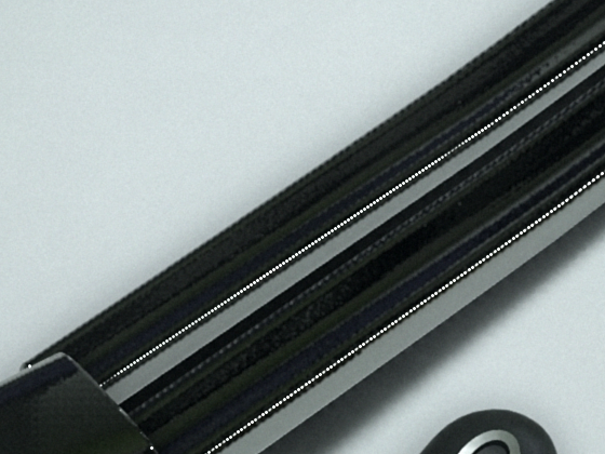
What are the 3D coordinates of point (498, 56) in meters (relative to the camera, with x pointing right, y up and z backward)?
(0.032, 0.028, -0.615)

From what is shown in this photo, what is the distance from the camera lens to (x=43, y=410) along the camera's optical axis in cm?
55.7

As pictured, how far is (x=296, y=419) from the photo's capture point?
572mm

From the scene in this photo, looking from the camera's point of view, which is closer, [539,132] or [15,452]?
[15,452]

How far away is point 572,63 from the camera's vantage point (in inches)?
24.30

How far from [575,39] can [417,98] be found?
1.23 inches

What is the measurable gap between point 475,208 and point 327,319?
34mm

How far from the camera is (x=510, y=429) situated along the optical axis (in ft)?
1.863

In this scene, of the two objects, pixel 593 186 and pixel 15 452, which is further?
pixel 593 186

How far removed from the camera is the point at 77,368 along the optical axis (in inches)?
22.20

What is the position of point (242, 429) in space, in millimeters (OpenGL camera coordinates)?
(-9, -30, -562)

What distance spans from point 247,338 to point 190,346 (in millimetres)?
11

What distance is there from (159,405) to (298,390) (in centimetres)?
2.2

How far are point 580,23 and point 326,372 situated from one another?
0.088m

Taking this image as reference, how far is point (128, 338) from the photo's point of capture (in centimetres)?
57.4

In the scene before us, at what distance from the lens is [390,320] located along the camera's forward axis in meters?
0.578

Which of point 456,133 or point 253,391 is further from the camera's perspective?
point 456,133

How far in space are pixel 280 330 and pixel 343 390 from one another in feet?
0.046

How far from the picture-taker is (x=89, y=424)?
55.6 centimetres

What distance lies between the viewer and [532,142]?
604mm

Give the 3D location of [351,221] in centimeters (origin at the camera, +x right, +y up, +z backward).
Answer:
(0.8, 0.1, -59.2)
